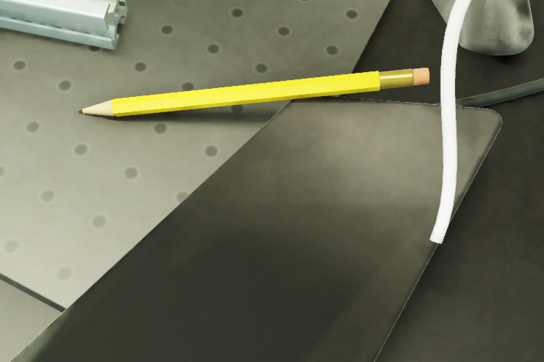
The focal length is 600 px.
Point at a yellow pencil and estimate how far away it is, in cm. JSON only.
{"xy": [419, 76], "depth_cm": 23.5}
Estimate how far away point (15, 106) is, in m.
0.27
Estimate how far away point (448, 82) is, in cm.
18.6
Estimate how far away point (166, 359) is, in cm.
20.4
